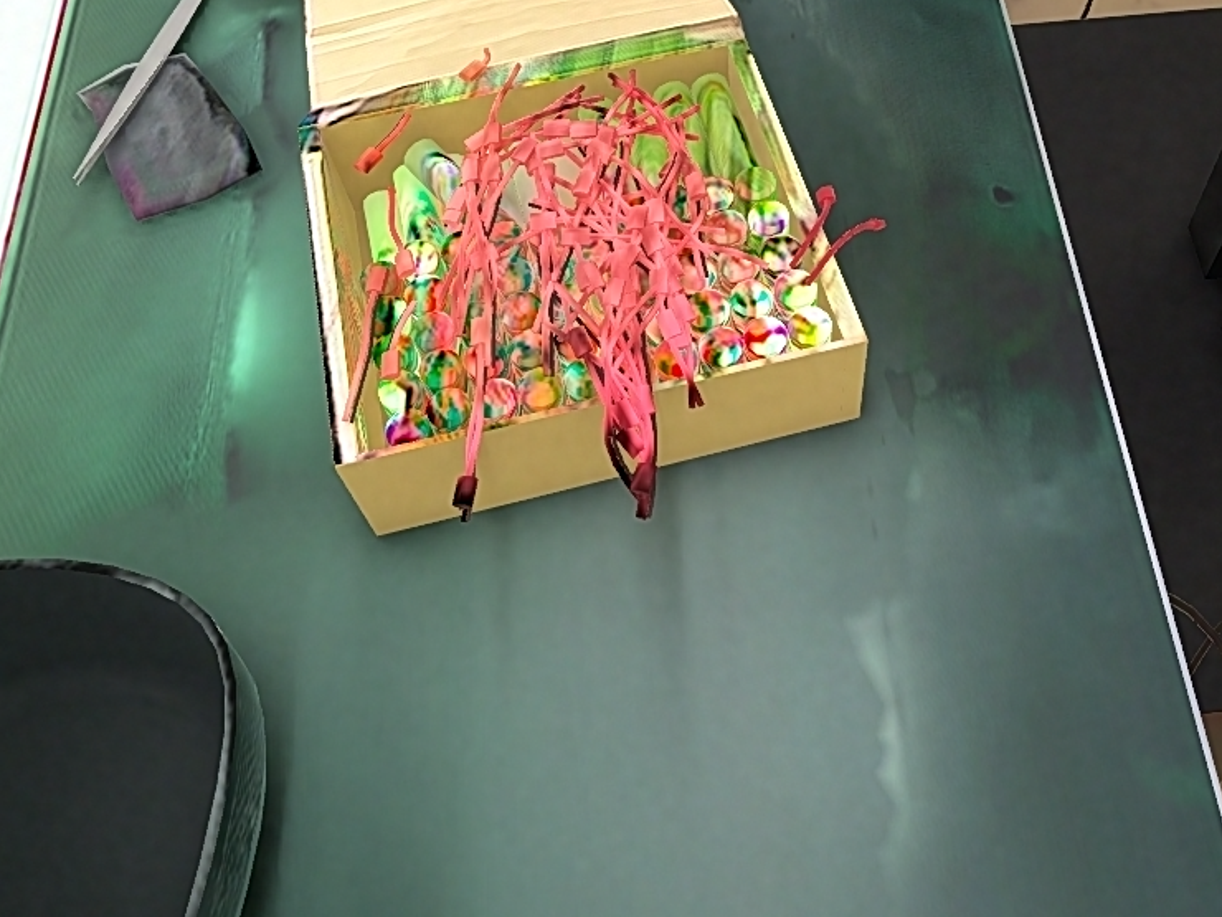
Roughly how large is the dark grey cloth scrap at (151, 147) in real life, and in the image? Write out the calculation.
Real span ≈ 5.1 cm
Edge pixels: (109, 170), (227, 107)
Span in pixels = √((227 - 109)² + (170 - 107)²) = 134 px
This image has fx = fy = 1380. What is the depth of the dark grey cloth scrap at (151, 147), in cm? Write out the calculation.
Distance from the camera = focal length · real span / span in pixels = 1380 · 5.1 / 134 = 52.5 cm
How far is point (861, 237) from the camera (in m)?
0.51
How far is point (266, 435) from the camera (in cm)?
47.7
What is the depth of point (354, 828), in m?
0.40
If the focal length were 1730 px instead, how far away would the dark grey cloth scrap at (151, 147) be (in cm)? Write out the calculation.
Distance from the camera = focal length · real span / span in pixels = 1730 · 5.1 / 134 = 65.8 cm
